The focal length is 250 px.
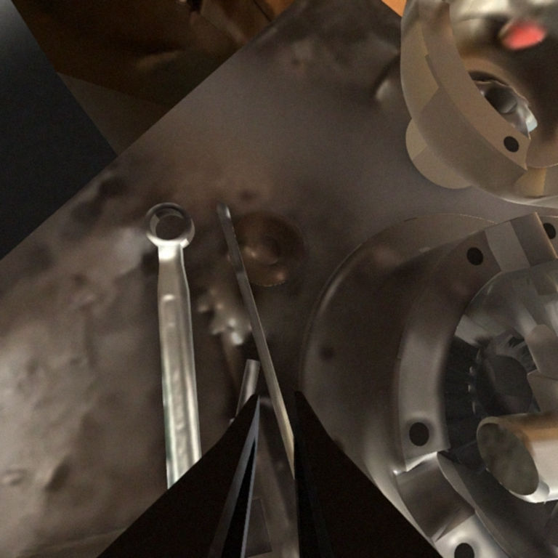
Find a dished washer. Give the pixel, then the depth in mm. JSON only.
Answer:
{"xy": [290, 257], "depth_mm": 166}

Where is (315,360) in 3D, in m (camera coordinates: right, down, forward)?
(0.020, 0.045, 0.139)

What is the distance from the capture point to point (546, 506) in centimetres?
12.1

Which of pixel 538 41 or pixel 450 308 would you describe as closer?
pixel 450 308

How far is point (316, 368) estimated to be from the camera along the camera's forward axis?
0.454ft

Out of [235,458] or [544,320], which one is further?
[544,320]

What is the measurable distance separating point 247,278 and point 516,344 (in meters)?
0.152

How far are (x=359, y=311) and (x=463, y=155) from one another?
92 millimetres

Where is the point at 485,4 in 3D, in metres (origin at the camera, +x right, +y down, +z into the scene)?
(0.129, -0.171, 0.158)

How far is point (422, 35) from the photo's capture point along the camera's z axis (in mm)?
115

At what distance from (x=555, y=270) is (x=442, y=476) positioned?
0.289ft

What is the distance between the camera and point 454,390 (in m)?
0.125

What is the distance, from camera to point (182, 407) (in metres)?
0.135

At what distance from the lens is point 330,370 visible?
139 mm

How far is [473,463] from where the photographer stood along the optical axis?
127mm

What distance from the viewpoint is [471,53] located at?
173 mm

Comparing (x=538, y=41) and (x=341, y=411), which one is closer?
(x=341, y=411)

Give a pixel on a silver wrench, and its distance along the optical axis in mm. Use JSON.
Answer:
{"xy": [174, 298], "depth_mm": 143}

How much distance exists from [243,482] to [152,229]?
13.6cm
